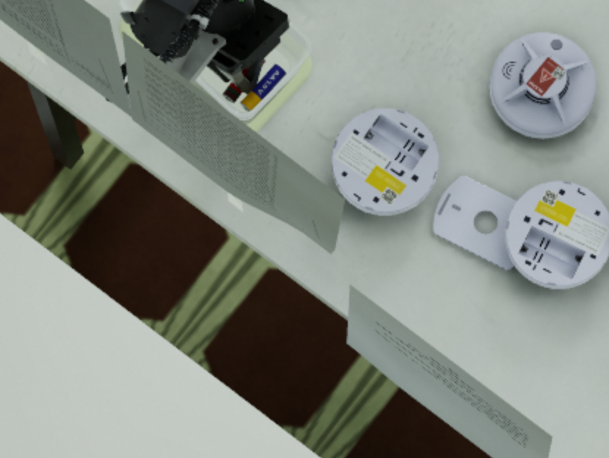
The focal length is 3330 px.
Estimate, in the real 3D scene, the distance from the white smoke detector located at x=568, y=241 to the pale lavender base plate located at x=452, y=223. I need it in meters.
0.11
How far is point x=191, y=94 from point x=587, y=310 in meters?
0.70
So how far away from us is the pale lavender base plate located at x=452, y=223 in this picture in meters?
3.02
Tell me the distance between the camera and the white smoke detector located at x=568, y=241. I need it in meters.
2.98
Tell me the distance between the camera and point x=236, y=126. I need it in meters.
2.42
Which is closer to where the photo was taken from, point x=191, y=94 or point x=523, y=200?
point x=191, y=94
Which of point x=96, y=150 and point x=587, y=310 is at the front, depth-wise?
point x=587, y=310
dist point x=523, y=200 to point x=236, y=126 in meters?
0.63
